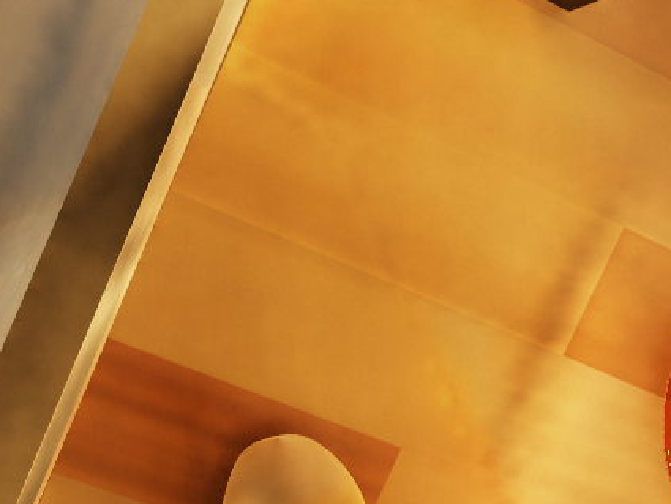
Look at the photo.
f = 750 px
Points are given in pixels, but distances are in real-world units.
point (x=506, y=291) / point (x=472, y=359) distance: 16 millimetres
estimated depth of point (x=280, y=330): 148 millimetres
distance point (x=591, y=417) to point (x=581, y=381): 9 millimetres
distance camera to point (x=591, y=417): 166 millimetres
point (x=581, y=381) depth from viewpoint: 164 millimetres
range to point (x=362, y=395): 154 millimetres
